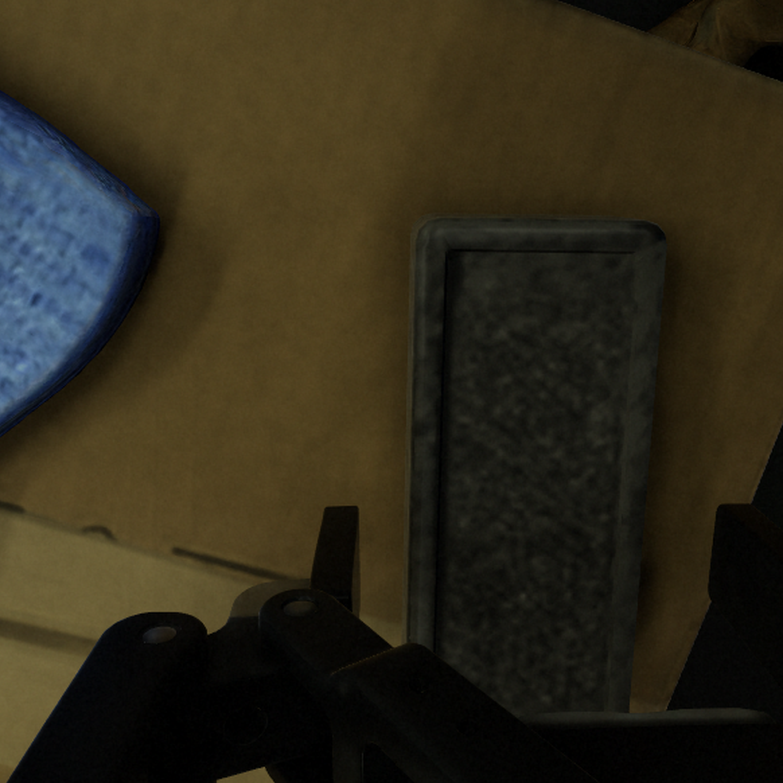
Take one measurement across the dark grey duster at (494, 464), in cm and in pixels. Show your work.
Physical span ~ 5.1 cm
Edge pixels: (404, 462), (648, 468)
Span in the image = sqrt((648 - 404)**2 + (468 - 462)**2) = 244 px
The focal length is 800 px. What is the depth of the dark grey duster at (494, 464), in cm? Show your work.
Distance from the camera = focal length * physical span / span in the image = 800 * 5.1 / 244 = 16.7 cm
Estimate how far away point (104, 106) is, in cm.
17.4
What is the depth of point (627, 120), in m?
0.183
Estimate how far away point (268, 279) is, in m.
0.185
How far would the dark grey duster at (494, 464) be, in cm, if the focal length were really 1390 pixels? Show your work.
Distance from the camera = focal length * physical span / span in the image = 1390 * 5.1 / 244 = 29.1 cm
